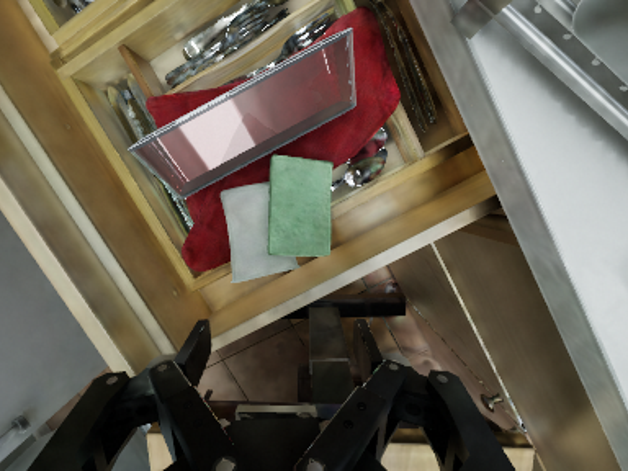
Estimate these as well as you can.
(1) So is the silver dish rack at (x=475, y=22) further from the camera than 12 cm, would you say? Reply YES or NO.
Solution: YES
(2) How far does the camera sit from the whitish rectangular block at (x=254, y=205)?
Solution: roughly 29.8 cm
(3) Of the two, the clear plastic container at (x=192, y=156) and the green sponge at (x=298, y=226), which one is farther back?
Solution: the green sponge
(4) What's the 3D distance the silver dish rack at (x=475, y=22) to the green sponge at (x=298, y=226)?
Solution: roughly 20.3 cm
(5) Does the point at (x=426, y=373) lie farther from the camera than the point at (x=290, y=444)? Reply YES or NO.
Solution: YES
